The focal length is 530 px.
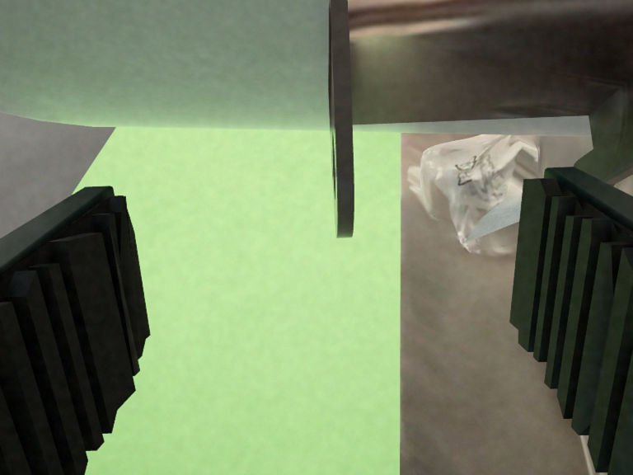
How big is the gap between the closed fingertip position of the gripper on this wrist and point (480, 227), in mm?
542

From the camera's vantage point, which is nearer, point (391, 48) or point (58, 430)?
point (58, 430)

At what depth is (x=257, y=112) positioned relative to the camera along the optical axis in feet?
0.48

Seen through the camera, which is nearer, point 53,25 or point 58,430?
point 58,430

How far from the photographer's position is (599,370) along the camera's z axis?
0.05 metres

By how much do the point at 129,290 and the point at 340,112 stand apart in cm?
4.5

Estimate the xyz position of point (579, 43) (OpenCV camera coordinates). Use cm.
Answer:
(4.7, -3.4, 9.4)

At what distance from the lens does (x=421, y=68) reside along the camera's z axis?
10.1 cm

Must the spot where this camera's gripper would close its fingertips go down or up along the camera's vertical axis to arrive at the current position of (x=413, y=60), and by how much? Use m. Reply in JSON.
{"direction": "up", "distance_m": 0.036}

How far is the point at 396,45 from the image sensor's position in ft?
0.30

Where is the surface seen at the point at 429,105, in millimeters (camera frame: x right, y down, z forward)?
(25, -29, 117)

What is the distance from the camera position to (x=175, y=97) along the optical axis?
13.5 cm

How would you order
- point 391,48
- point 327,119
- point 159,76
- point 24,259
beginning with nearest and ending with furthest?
point 24,259 < point 391,48 < point 159,76 < point 327,119

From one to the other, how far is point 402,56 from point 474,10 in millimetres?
14

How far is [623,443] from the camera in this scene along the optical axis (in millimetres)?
49

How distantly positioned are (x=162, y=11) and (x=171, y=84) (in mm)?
27

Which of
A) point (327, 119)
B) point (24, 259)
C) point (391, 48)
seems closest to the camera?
point (24, 259)

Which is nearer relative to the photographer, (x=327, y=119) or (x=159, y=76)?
(x=159, y=76)

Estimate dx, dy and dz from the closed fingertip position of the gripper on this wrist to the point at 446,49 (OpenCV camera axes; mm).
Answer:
(21, -36, 16)

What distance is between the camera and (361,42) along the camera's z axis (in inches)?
3.59

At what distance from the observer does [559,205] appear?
62 millimetres

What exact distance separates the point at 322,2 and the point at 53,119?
0.10 metres

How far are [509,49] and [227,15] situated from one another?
5.3cm

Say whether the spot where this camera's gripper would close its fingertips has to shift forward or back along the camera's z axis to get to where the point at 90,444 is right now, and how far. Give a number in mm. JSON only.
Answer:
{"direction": "back", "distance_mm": 19}

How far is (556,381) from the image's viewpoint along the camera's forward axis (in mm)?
65

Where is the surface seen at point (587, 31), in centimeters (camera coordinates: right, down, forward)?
(4.6, -3.5, 9.0)

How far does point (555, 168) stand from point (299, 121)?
9.4 centimetres
